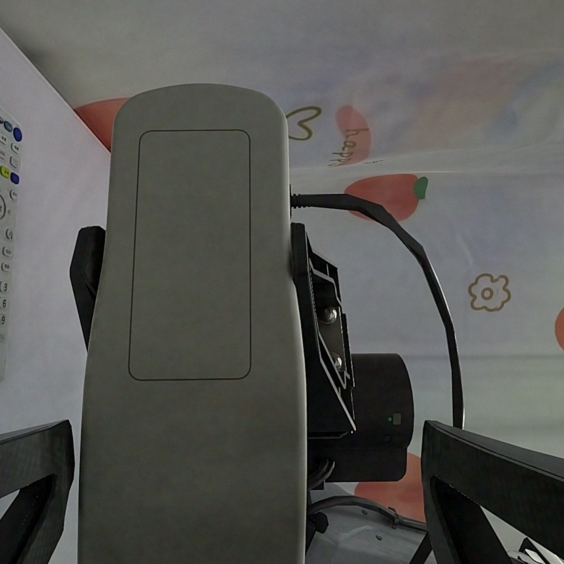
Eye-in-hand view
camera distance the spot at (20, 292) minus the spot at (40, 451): 0.235 m.
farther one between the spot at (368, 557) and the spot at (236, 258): The spot at (368, 557).
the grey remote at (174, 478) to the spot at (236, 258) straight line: 0.049 m.
